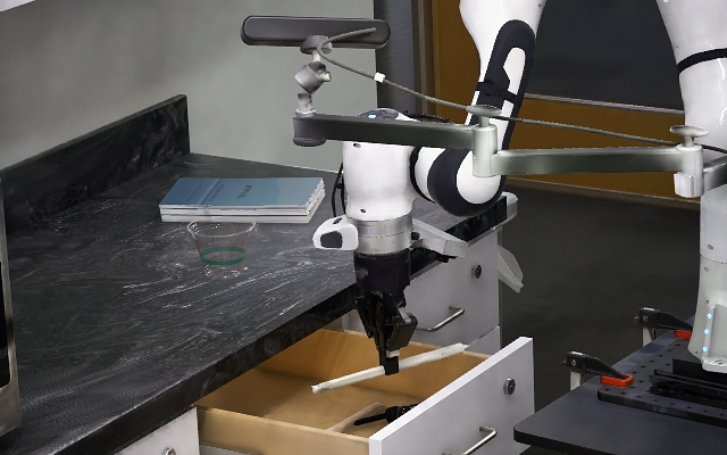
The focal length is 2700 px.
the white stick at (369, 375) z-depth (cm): 361
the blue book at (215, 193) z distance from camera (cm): 420
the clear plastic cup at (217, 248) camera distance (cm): 386
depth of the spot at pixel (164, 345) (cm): 364
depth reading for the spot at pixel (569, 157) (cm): 305
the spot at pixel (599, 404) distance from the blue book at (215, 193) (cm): 82
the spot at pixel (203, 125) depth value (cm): 457
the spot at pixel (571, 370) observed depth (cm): 375
